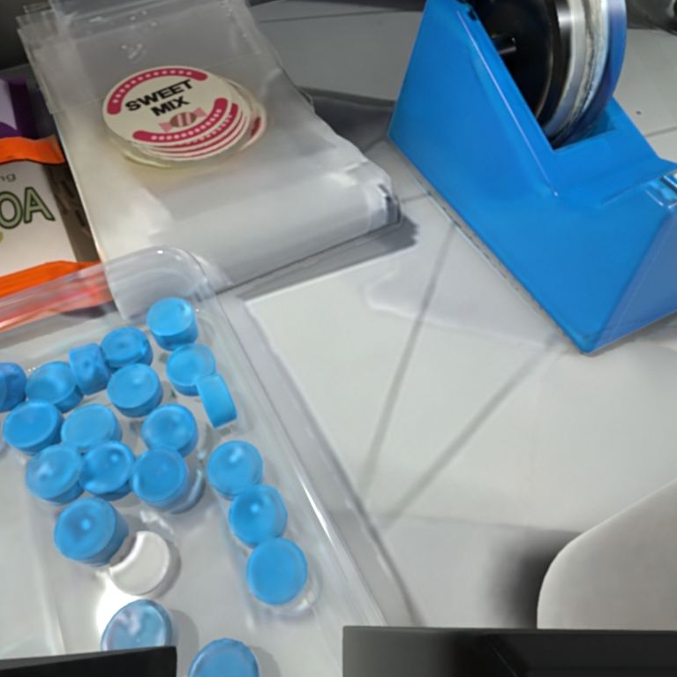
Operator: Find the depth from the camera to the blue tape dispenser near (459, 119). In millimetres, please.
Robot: About 238 millimetres from the camera.
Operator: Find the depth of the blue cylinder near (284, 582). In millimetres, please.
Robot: About 156 millimetres from the camera.
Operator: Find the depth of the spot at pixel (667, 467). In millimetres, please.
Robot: About 194 millimetres from the camera.
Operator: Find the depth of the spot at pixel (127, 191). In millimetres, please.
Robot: About 234 millimetres from the camera.
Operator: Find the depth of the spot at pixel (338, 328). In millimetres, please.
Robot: About 222 millimetres from the camera.
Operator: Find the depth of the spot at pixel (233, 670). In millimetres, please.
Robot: About 141 millimetres from the camera.
